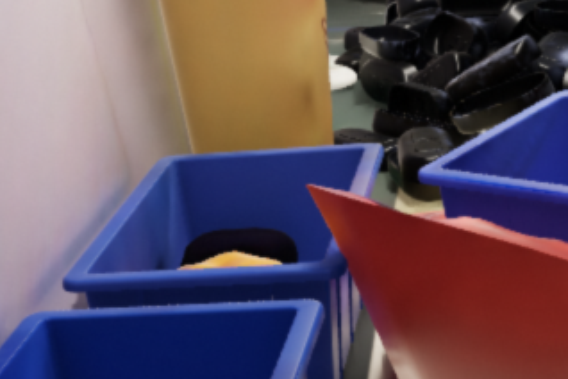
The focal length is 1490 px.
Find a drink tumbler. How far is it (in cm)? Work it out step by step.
Pixel: (249, 65)
Endpoints: (166, 33), (325, 12)
Size in the image = √((325 - 166)² + (33 - 12)²) = 160 px
Real size ≈ 7.3 cm
Depth = focal length · real size / size in the image = 1490 · 7.3 / 160 = 68.0 cm
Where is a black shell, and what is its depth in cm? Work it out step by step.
Pixel: (524, 45)
Endpoints: (448, 98), (537, 43)
Size in the image = √((537 - 448)² + (98 - 43)²) = 105 px
Real size ≈ 5.6 cm
Depth = focal length · real size / size in the image = 1490 · 5.6 / 105 = 79.5 cm
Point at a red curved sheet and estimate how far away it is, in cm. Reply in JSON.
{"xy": [506, 295], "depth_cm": 45.8}
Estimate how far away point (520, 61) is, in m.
0.777
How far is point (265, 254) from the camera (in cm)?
60.5
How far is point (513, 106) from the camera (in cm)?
74.6
